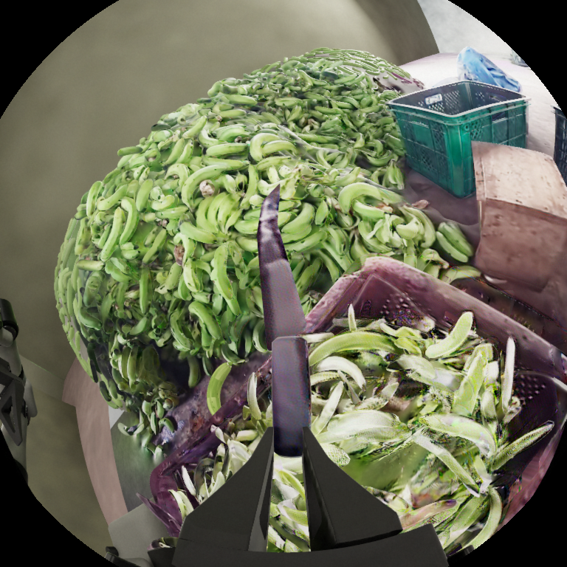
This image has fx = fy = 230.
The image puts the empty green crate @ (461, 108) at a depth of 0.558 meters.
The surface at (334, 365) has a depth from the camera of 0.223 meters.
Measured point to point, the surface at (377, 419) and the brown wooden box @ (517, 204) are 0.434 meters apart.
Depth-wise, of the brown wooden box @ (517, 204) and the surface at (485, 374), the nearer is the surface at (485, 374).
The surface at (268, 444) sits 0.084 meters from the camera.
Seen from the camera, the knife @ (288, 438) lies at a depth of 0.100 meters.
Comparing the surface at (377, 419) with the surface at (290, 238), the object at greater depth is the surface at (290, 238).
